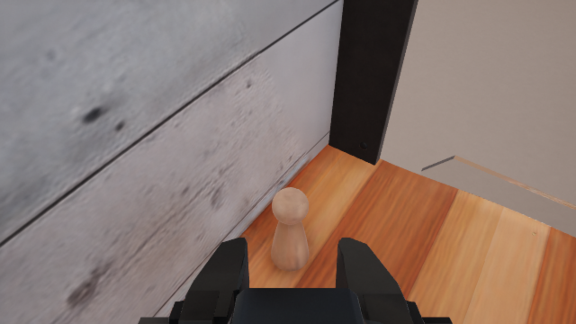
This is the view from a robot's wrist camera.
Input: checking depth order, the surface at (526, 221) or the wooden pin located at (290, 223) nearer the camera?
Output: the wooden pin located at (290, 223)
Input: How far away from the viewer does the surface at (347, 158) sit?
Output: 0.310 meters
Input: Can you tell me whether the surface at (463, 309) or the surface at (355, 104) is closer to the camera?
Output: the surface at (463, 309)
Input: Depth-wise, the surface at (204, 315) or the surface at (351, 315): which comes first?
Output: the surface at (351, 315)
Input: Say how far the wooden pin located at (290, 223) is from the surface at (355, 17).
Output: 0.128 meters
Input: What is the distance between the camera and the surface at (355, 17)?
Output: 0.236 meters
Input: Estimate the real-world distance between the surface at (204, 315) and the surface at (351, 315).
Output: 0.049 meters
